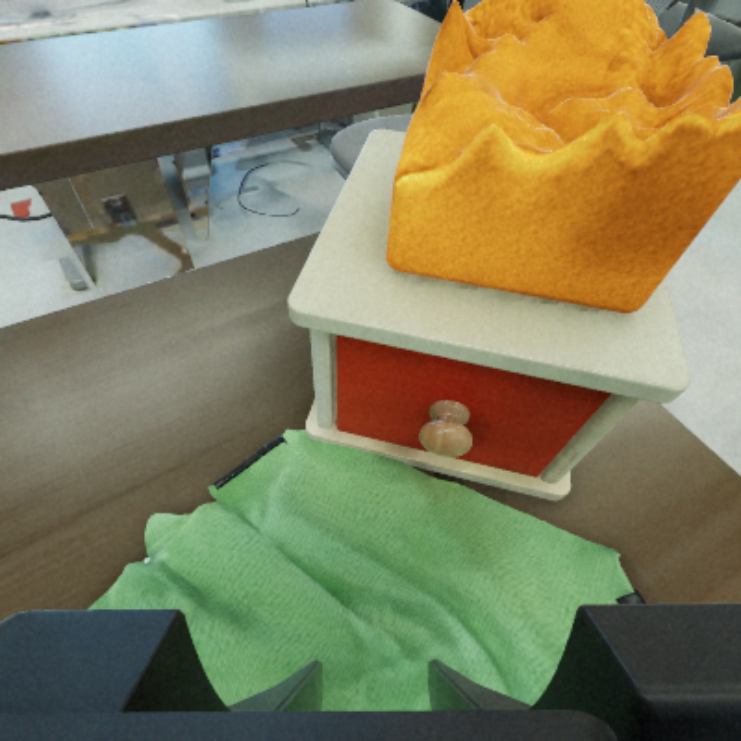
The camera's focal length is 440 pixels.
Measured against the claw, the spot at pixel (84, 37) lies left.
The wooden box located at (512, 386) lies to the gripper's right.
For alignment with the spot at pixel (614, 458), the direction of travel is right.
